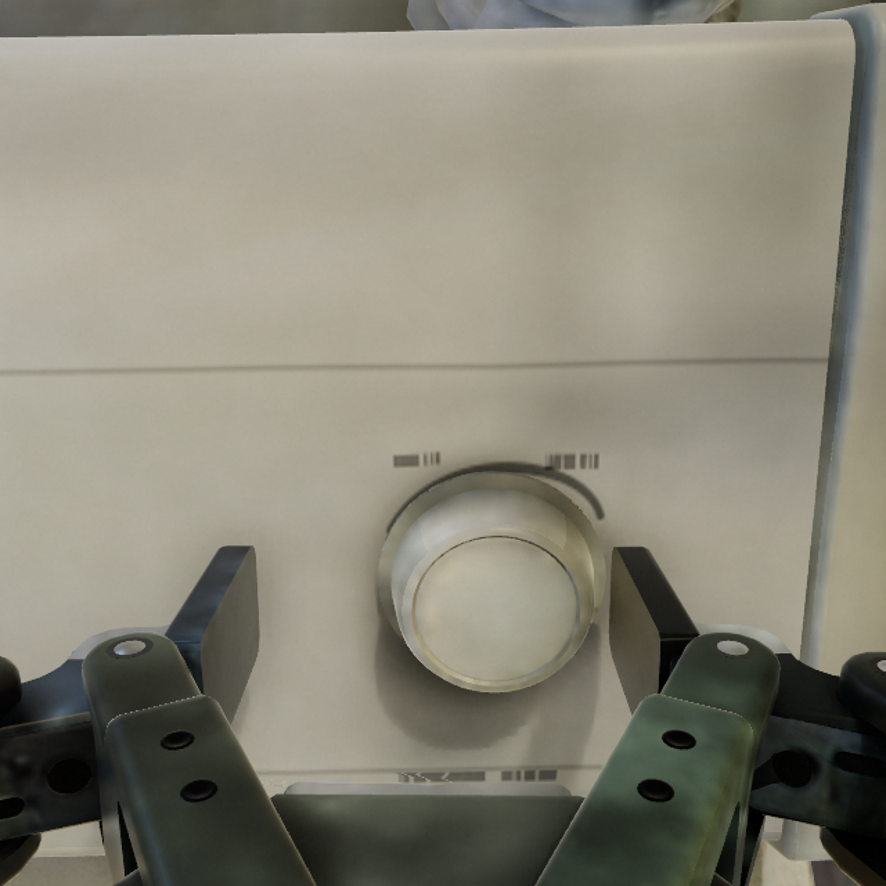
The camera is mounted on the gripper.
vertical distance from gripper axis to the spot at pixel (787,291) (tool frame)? up: 5.4 cm
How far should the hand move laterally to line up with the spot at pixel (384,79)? left: 0.8 cm
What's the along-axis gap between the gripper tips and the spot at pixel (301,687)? 0.8 cm
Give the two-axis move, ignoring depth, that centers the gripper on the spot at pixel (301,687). left: 2.8 cm, down: 2.7 cm
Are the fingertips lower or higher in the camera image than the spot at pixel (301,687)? higher
